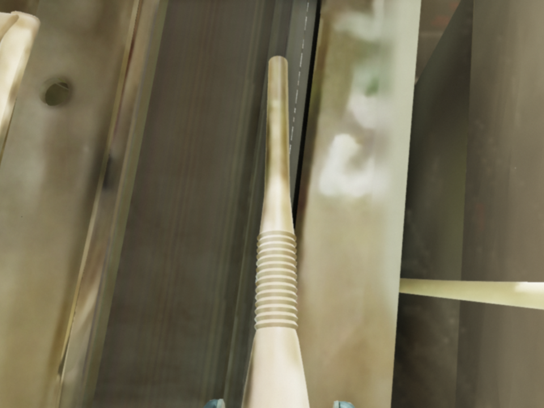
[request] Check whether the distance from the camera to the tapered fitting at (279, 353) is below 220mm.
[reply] Yes
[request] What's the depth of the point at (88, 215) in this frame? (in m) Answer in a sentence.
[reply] The point at (88, 215) lies at roughly 0.162m from the camera.
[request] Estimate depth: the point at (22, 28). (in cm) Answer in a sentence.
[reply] The camera is separated from the point at (22, 28) by 13.1cm.
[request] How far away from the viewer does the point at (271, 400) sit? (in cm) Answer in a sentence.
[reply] The point at (271, 400) has a depth from the camera of 8.5cm.
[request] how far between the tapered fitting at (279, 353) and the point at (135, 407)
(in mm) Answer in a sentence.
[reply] The tapered fitting at (279, 353) and the point at (135, 407) are 78mm apart.
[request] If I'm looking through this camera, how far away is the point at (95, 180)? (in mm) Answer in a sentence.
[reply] Measured from the camera, the point at (95, 180) is 164mm away.
